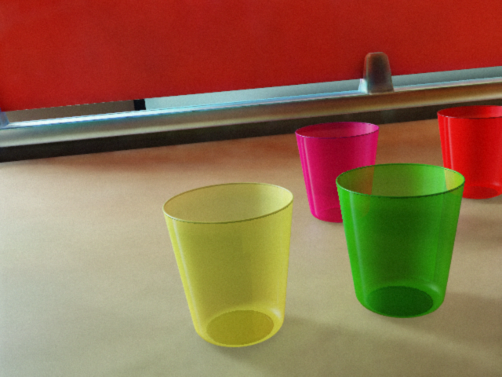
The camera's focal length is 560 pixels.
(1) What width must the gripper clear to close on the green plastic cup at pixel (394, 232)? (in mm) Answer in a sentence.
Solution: I'd put it at 64 millimeters.
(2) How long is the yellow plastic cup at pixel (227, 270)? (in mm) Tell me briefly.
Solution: Approximately 105 millimeters.
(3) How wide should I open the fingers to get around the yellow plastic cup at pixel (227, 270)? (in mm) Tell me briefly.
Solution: Best guess: 65 millimeters.
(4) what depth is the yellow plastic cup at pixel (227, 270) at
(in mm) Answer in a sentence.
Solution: The depth is 305 millimeters.
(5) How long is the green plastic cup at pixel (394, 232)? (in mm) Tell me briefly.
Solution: Probably 106 millimeters.
